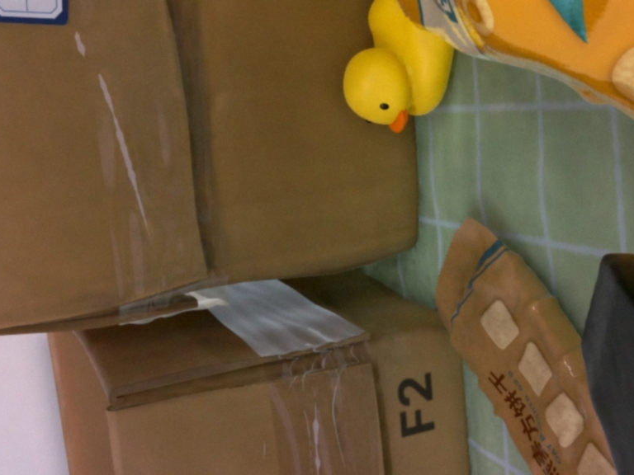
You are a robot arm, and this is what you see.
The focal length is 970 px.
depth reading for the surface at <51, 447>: 0.574 m
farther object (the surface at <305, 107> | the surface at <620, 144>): the surface at <305, 107>
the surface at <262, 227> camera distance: 0.393 m
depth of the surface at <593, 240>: 0.313 m
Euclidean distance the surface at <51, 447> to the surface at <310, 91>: 0.299 m
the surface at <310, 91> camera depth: 0.392 m
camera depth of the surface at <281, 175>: 0.392 m
